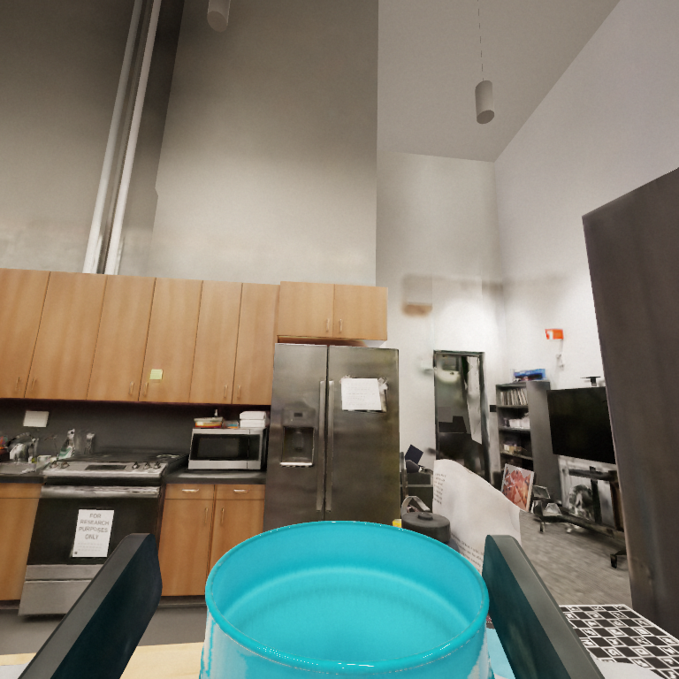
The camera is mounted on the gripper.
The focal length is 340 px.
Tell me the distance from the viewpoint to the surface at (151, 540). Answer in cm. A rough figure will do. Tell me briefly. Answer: 9 cm or so.
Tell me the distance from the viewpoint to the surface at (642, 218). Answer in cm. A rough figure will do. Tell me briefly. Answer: 77 cm or so.
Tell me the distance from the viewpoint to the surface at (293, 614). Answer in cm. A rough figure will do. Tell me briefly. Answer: 12 cm or so.
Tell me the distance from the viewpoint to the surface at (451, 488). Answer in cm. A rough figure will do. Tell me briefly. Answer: 53 cm or so.
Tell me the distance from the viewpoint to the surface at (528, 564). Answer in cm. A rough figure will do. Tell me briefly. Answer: 8 cm or so.
